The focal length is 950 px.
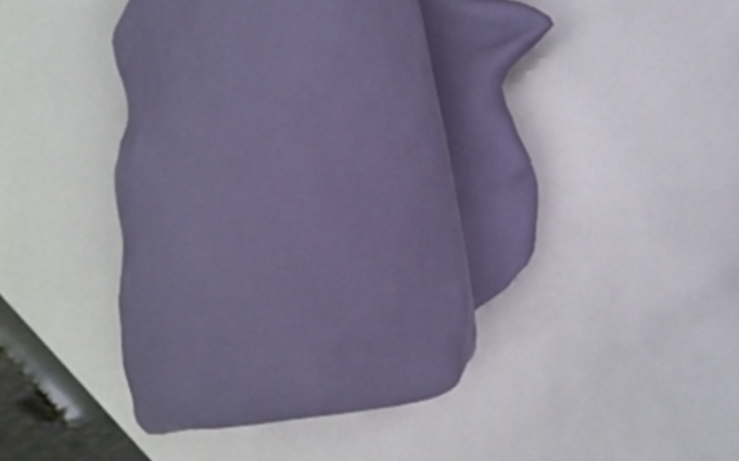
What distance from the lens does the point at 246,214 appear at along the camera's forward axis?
183 mm

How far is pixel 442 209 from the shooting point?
196 millimetres

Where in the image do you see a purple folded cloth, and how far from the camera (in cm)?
(276, 47), 18.0 cm

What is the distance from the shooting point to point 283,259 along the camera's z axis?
0.183 m

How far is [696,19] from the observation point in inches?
9.01

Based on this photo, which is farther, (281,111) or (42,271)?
(42,271)

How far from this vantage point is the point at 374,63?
0.606 ft

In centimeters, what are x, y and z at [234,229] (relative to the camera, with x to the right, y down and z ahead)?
(-2.6, 0.0, 18.3)

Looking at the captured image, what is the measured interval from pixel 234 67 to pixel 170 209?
31 millimetres

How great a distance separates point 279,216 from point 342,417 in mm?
95

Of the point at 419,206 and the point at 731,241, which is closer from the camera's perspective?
the point at 419,206

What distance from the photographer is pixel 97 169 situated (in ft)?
0.787

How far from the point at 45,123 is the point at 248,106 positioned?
8.0 cm

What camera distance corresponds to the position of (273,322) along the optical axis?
0.607 ft

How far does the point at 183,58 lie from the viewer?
18.3 centimetres

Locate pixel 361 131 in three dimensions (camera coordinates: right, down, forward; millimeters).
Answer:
(-2, -19, 184)

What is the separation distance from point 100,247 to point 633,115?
0.458ft

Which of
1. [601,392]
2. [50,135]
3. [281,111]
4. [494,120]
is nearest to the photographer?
[281,111]
